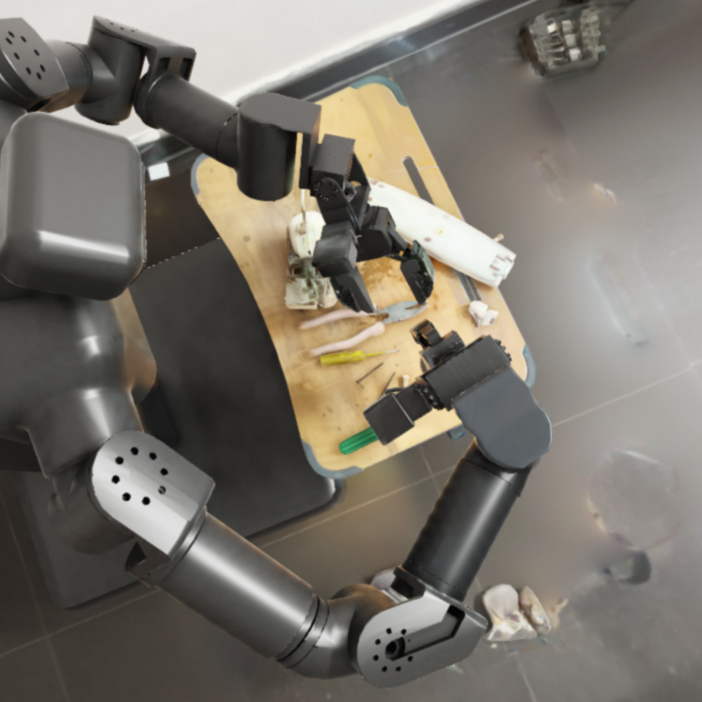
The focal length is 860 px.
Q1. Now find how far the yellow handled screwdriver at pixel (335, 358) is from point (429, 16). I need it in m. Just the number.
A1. 0.9

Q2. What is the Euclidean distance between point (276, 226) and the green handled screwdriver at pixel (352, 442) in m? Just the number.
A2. 0.4

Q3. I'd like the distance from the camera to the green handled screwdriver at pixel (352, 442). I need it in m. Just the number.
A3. 1.3

